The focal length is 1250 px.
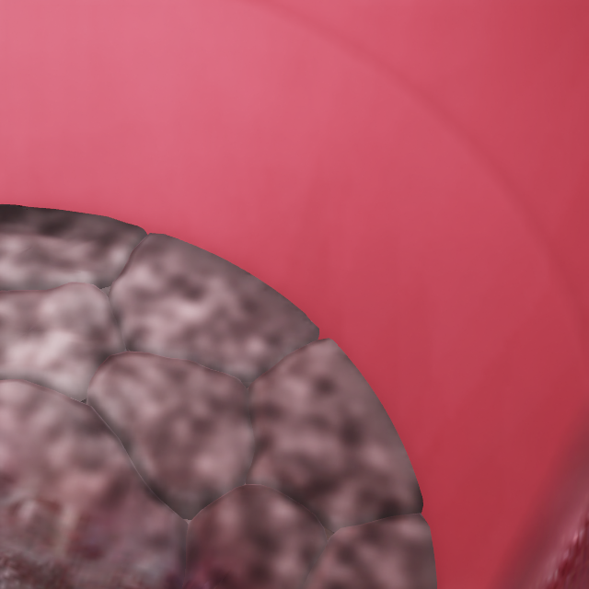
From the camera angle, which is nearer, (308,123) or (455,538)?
(455,538)

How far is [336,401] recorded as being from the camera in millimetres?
377

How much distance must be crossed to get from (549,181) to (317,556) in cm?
12.3

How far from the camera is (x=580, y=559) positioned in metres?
0.263

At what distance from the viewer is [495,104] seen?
31.3 cm

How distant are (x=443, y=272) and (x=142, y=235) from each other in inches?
4.70

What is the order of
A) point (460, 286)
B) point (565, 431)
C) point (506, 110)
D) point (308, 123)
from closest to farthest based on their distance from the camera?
point (565, 431)
point (506, 110)
point (460, 286)
point (308, 123)

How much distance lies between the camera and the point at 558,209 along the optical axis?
299mm

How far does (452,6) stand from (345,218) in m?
0.078

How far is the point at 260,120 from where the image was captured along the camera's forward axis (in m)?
0.375

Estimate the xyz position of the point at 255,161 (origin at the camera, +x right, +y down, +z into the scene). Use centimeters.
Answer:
(-1.2, -4.1, 38.4)

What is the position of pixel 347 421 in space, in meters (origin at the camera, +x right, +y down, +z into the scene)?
(0.016, 0.038, 0.373)

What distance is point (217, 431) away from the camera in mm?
369

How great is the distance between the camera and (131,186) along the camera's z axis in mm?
409

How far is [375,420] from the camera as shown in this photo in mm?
374

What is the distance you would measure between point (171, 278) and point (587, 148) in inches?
6.43

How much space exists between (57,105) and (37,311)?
6.6 centimetres

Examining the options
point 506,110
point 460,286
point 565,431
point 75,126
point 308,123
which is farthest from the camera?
point 75,126

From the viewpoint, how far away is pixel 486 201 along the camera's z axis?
0.321 metres

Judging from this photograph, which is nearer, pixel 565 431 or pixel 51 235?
pixel 565 431

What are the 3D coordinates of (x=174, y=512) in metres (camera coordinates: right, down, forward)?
(-0.034, 0.062, 0.357)

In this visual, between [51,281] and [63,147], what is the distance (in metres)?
0.044
